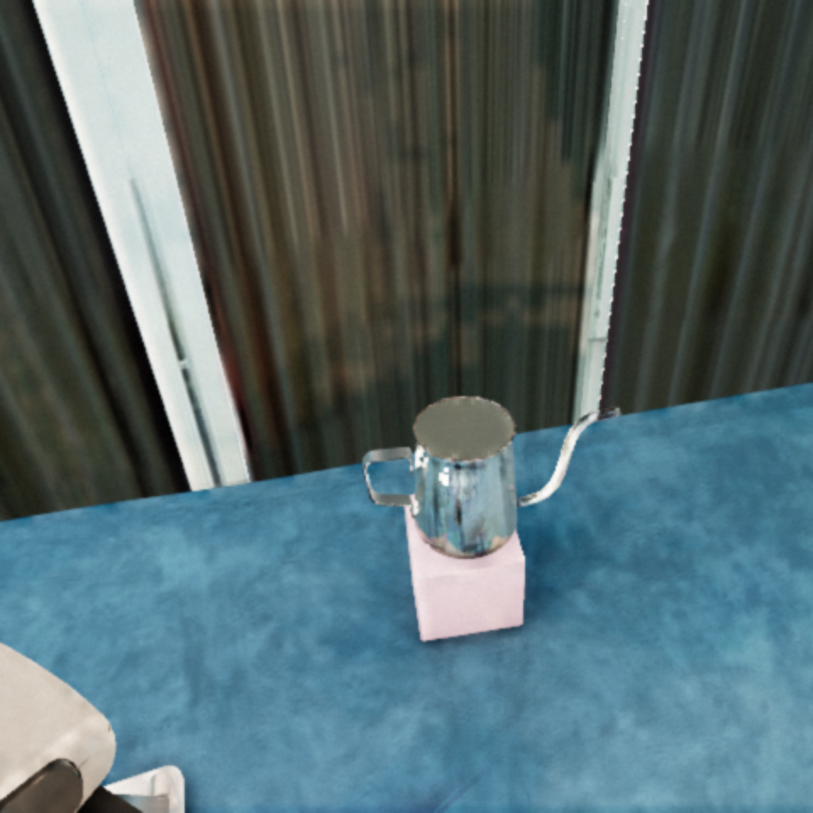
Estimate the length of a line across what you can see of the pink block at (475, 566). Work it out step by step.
Real size ≈ 7.3 cm
Endpoints: (411, 574), (524, 561)
Size in pixels = sqrt((524 - 411)^2 + (574 - 561)^2) = 114 px
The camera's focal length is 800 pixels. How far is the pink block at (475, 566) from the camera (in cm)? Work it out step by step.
Depth = focal length * real size / size in pixels = 800 * 7.3 / 114 = 51.2 cm
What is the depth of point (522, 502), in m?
0.531
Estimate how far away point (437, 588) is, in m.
0.509
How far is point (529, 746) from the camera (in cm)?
48.1
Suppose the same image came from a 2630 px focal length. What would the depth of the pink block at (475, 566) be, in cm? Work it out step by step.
Depth = focal length * real size / size in pixels = 2630 * 7.3 / 114 = 168.4 cm
